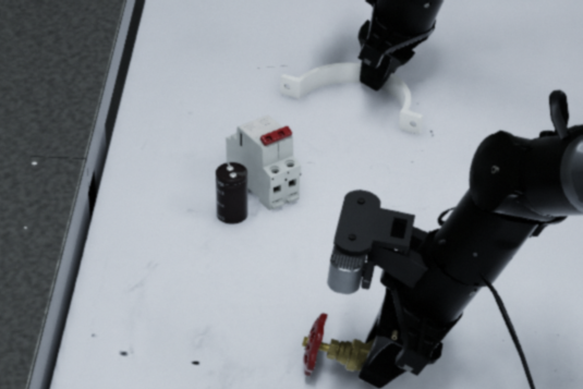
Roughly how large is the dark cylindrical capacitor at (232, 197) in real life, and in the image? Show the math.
Physical span ≈ 5.5 cm
Endpoints: (232, 162), (232, 224)
Apparent span = 224 - 162 = 62 px
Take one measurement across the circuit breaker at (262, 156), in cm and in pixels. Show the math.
Physical span ≈ 8.1 cm
Endpoints: (249, 122), (283, 205)
Apparent span = √((283 - 249)² + (205 - 122)²) = 90 px
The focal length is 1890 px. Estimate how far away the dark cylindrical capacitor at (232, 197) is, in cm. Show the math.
Depth = focal length × physical span / apparent span = 1890 × 5.5 / 62 = 167.7 cm
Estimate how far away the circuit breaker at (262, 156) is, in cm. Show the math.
Depth = focal length × physical span / apparent span = 1890 × 8.1 / 90 = 170.1 cm
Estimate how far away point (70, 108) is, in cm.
166.1
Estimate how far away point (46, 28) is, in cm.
176.3
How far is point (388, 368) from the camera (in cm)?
148.9
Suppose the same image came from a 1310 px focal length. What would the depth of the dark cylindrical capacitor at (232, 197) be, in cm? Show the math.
Depth = focal length × physical span / apparent span = 1310 × 5.5 / 62 = 116.2 cm
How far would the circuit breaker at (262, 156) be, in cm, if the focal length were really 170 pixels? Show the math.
Depth = focal length × physical span / apparent span = 170 × 8.1 / 90 = 15.3 cm
